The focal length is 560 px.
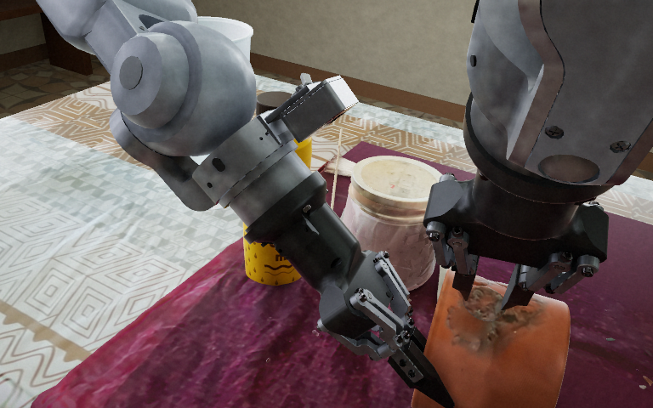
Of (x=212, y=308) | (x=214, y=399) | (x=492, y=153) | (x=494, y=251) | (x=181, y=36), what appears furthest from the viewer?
(x=212, y=308)

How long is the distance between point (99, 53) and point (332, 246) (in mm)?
211

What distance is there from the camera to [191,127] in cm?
37.4

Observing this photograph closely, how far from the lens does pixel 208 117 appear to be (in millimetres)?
375

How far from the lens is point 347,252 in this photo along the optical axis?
397 mm

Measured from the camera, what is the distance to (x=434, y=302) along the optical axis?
598 millimetres

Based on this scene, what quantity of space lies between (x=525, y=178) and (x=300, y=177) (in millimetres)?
203

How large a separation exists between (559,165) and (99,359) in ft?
1.505

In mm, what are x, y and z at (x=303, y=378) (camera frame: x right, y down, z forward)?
(-20, 155, 501)

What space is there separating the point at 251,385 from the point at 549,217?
32.6 centimetres

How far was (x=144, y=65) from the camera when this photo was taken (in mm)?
363

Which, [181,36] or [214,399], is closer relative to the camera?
[181,36]

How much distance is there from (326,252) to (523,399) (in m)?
0.174

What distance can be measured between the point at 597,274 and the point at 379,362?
0.304m

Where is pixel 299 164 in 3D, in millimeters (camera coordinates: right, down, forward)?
(-19, -28, 401)

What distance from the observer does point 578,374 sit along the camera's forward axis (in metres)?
0.525

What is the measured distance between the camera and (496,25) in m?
0.182

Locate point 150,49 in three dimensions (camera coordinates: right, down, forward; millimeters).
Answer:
(-112, -99, 362)

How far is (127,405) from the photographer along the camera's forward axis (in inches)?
18.31

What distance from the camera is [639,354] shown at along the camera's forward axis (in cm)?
55.3

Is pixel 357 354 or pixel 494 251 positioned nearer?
pixel 494 251

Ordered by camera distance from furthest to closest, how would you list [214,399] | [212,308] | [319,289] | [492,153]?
[212,308], [214,399], [319,289], [492,153]

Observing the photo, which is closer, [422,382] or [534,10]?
[534,10]
